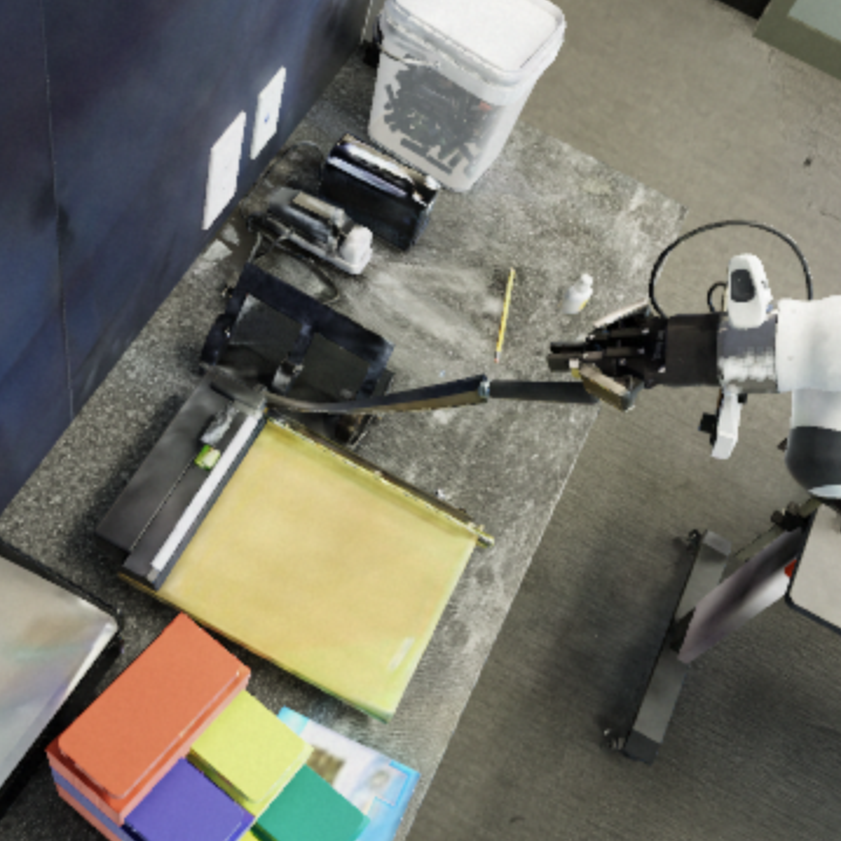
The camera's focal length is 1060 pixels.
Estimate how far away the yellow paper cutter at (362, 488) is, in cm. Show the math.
True size ≈ 41.9 cm
Edges: (199, 381), (468, 557)
Size in the image = sqrt((468 - 199)^2 + (557 - 381)^2) = 321 px
Distance = focal length * true size / size in the image = 1060 * 41.9 / 321 = 138.4 cm
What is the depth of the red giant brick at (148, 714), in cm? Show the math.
True size ≈ 19.5 cm
Edges: (79, 790), (215, 641)
Size in the image = sqrt((215 - 79)^2 + (790 - 641)^2) = 202 px
Distance = focal length * true size / size in the image = 1060 * 19.5 / 202 = 102.3 cm
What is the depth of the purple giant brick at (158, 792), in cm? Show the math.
True size ≈ 11.4 cm
Edges: (118, 838), (188, 759)
Size in the image = sqrt((188 - 118)^2 + (838 - 759)^2) = 106 px
Distance = focal length * true size / size in the image = 1060 * 11.4 / 106 = 114.0 cm
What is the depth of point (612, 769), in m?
2.27
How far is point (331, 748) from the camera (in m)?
1.28
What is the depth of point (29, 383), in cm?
119.9
